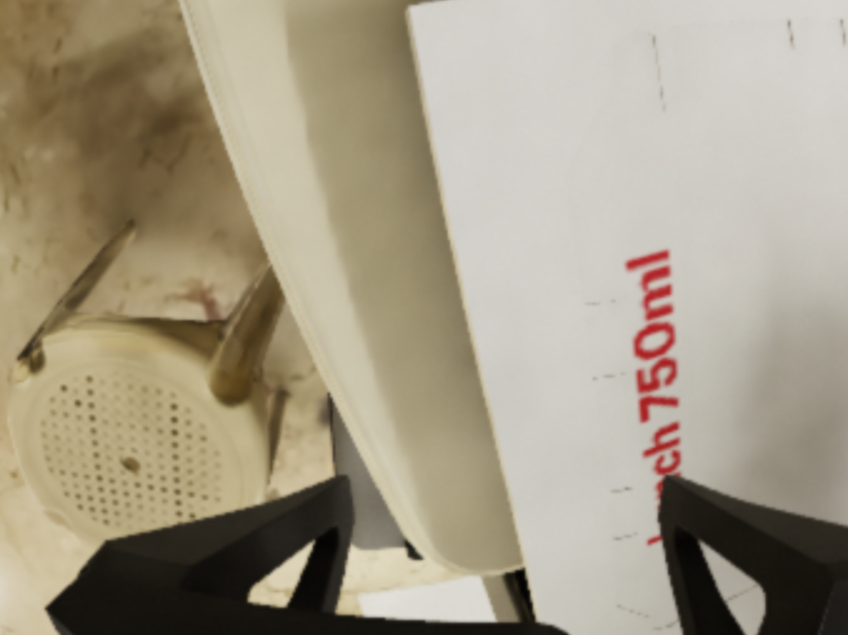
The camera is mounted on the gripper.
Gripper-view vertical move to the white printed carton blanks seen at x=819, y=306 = up
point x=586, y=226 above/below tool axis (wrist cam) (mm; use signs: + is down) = -62
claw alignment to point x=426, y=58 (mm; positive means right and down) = (-22, -111)
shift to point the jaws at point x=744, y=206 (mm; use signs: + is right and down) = (+84, -68)
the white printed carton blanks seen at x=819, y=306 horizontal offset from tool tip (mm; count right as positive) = +132
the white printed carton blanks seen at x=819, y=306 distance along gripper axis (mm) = 88
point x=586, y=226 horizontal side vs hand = right
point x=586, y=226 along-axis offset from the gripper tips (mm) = 55
